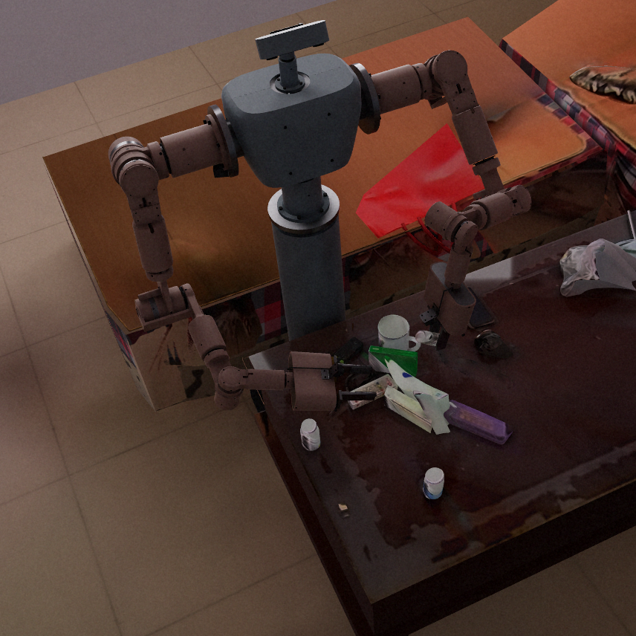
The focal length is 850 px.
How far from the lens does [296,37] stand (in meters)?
1.763

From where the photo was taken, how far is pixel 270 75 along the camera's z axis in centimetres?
193.7

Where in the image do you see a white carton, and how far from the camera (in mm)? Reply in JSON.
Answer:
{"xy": [404, 408], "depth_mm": 2099}

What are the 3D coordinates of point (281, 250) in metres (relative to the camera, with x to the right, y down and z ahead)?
(-0.094, -0.176, 2.217)

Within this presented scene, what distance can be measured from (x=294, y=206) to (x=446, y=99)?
44.8 cm

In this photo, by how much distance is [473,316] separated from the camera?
2.325 m

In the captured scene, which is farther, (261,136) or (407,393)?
(407,393)

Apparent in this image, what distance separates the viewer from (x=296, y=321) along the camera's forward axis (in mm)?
2406

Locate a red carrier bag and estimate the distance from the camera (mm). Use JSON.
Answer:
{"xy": [441, 164], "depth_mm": 2912}

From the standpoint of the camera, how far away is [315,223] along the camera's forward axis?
2.132 metres

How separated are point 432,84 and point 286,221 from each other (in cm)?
48.7

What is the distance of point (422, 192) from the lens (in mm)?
2821

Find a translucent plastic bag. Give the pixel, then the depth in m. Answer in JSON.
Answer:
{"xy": [596, 271], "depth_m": 2.290}

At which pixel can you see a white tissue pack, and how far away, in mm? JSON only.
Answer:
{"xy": [431, 405], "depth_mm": 2062}

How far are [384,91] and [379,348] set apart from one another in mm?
637

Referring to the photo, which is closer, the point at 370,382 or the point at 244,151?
the point at 244,151

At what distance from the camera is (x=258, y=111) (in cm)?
184.4

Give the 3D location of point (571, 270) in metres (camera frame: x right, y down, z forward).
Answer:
(0.706, -0.133, 2.358)

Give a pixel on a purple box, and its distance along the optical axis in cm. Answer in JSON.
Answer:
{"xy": [461, 420], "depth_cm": 207.9}

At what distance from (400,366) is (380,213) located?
2.424ft

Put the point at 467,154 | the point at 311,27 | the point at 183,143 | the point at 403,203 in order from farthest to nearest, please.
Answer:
1. the point at 403,203
2. the point at 467,154
3. the point at 183,143
4. the point at 311,27

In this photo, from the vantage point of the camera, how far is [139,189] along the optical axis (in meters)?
1.862
